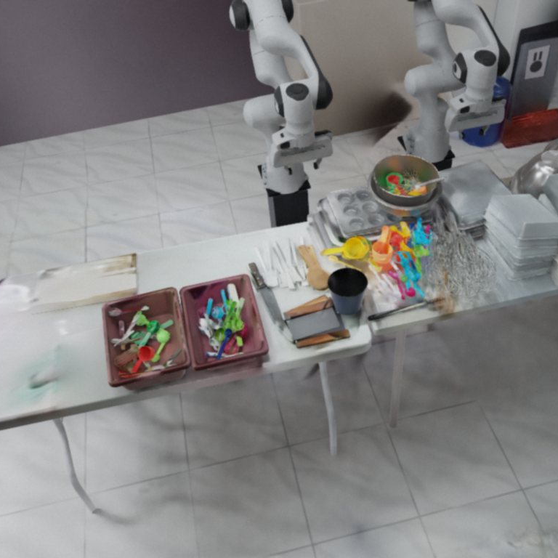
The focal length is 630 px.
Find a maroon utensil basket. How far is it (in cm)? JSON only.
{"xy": [126, 322], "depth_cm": 204.0}
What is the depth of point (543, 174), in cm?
213.3
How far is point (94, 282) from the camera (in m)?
2.183
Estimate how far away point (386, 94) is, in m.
3.888
